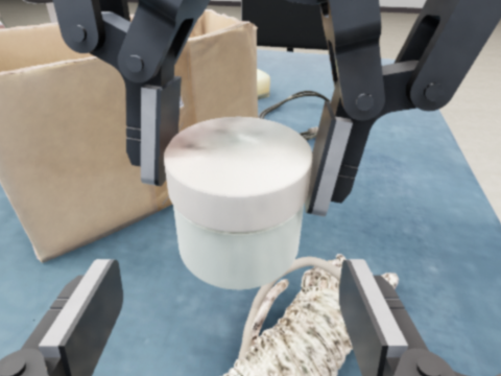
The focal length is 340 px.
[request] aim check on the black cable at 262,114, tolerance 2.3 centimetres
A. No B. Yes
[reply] A
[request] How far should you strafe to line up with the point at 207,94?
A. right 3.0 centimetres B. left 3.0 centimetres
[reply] B
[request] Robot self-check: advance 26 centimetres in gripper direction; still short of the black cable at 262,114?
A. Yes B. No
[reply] A
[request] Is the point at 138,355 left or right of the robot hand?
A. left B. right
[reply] A
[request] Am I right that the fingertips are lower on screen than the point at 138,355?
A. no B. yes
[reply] A
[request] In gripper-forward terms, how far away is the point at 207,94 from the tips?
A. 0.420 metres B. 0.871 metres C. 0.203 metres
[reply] C
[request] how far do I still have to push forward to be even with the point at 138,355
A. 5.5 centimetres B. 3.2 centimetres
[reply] A
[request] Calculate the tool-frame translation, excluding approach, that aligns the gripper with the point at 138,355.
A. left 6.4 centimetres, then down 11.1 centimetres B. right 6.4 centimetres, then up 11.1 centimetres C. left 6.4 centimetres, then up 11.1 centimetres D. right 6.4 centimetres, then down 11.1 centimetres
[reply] A
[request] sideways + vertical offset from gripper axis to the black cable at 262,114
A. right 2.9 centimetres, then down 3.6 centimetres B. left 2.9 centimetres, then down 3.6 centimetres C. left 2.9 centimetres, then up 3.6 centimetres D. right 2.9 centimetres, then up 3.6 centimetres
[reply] A
